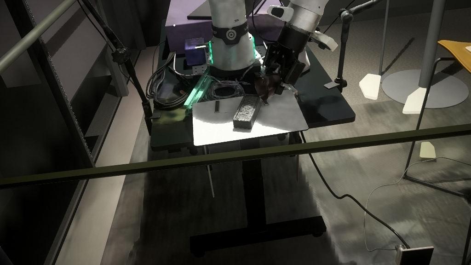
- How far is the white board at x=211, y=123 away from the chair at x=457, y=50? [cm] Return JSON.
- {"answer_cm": 94.3}
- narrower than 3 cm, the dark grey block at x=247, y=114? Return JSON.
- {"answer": false}
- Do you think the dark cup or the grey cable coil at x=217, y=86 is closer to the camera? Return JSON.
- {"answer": "dark cup"}
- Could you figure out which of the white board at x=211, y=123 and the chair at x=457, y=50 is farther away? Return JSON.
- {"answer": "chair"}
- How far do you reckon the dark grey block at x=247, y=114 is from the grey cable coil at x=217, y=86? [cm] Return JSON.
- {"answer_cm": 29.4}
